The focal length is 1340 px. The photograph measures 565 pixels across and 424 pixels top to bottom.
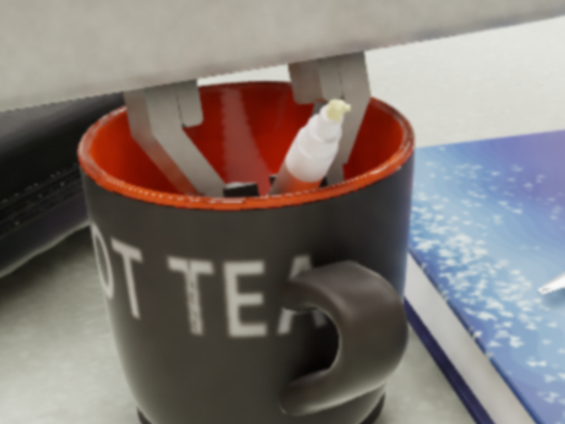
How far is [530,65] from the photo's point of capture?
0.660 meters

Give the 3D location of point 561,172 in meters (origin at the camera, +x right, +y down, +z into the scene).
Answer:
(0.100, -0.014, 0.476)

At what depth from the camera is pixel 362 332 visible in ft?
1.005

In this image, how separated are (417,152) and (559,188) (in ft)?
0.196

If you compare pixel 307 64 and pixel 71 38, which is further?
pixel 307 64

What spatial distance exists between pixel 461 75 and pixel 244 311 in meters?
0.346

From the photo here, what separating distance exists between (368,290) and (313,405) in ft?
0.135

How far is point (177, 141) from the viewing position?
335 mm

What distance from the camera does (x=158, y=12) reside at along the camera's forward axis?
32.4 centimetres

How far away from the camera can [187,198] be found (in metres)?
0.319

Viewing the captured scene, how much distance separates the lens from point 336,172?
0.352 meters

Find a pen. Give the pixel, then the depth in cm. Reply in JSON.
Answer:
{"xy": [320, 145], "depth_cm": 31.0}

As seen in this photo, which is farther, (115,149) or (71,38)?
(115,149)

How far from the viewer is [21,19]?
0.313 meters

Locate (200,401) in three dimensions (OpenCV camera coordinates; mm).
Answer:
(-21, 49, 346)

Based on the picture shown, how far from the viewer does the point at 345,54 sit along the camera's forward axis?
0.350 meters

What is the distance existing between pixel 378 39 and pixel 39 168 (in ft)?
0.493

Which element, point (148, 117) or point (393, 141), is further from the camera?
point (393, 141)
